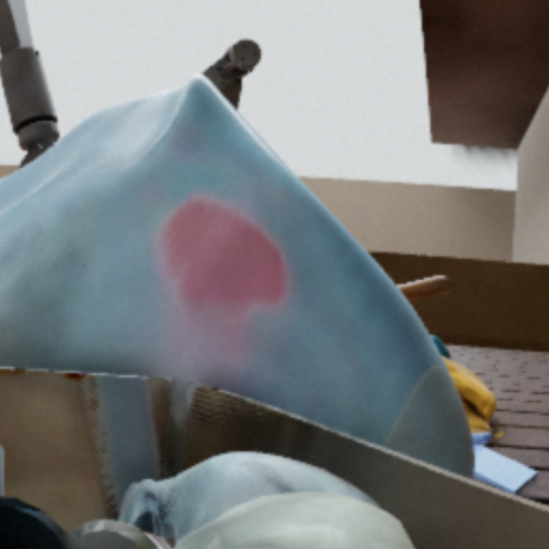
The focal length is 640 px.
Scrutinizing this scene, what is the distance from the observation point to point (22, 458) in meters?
0.144

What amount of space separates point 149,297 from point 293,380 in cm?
4.9

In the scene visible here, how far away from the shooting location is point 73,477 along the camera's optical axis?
15.5cm

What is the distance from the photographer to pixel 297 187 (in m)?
0.208

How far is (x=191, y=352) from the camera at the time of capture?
18.1 cm

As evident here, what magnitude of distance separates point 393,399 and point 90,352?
97 millimetres

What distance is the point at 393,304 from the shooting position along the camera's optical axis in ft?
0.724

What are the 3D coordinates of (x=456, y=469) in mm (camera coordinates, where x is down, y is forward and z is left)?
(73, 222, -67)

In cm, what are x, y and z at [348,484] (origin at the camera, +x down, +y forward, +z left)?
(4.7, 13.7, -1.6)

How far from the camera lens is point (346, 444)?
0.456 ft

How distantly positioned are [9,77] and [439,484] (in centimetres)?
86.0

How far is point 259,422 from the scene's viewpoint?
6.22 inches

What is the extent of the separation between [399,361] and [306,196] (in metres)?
0.064

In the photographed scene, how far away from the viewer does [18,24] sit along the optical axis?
2.729 ft

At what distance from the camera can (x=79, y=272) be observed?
176 mm

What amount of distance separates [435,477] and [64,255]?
0.382 feet

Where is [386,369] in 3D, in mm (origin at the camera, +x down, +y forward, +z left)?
(32, 205, -37)
